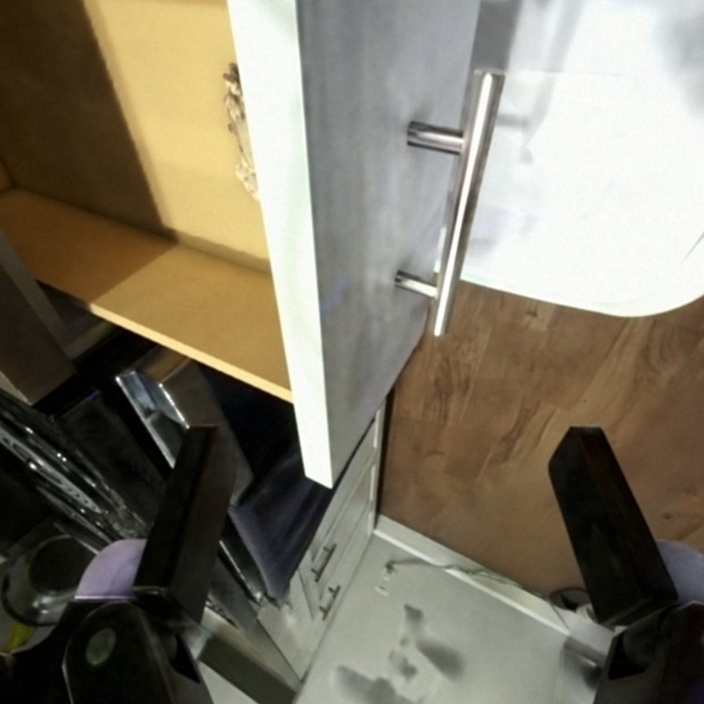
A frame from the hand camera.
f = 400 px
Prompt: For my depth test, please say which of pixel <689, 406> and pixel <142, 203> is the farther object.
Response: Pixel <689, 406>.

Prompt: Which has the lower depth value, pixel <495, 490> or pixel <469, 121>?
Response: Pixel <469, 121>.

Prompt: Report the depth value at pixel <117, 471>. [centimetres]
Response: 37.5 cm.

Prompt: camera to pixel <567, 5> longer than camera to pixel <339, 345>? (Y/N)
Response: Y.

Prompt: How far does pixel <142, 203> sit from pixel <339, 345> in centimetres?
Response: 30.2 cm.

